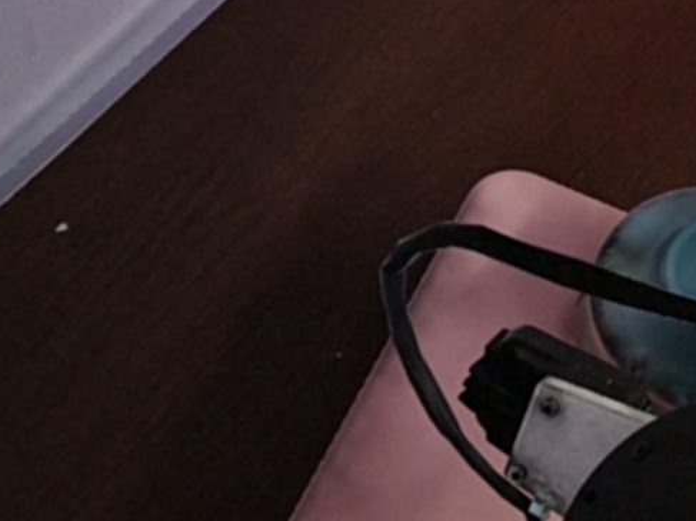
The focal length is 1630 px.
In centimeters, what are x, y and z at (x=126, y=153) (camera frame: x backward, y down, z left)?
(-85.6, -5.6, 11.6)

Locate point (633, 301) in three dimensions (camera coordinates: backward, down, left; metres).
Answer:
(-0.370, 0.009, -0.065)

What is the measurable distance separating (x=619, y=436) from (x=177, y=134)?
1.497ft

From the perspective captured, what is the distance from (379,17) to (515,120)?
99 millimetres

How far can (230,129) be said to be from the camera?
2.833 ft

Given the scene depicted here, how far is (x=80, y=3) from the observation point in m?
0.873

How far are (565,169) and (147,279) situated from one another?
0.224 meters

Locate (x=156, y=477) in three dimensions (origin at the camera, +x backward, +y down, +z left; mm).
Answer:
(-766, 102, 90)

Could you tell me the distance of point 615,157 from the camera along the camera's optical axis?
2.808 ft

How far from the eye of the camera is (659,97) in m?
0.875

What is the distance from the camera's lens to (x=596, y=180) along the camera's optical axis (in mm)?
849

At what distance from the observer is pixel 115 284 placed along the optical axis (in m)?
0.817

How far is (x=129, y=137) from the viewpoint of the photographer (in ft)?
2.823

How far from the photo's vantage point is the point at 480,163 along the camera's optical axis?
854 mm

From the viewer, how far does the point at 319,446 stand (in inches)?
30.47

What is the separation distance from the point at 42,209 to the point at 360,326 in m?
0.176
